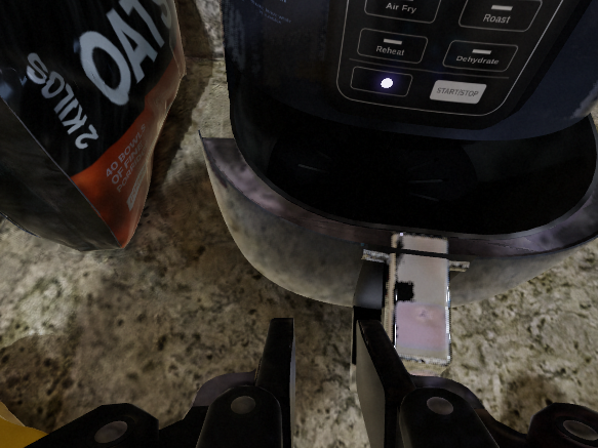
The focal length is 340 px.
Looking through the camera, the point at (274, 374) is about 6.9 cm away.
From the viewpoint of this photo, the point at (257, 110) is 27.3 cm away.
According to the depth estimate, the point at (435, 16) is 13.6 cm from the camera.
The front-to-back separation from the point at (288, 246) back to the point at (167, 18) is 13.5 cm.
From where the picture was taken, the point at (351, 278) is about 19.2 cm away.
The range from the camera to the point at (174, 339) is 29.8 cm.
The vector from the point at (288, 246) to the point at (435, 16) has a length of 12.3 cm.
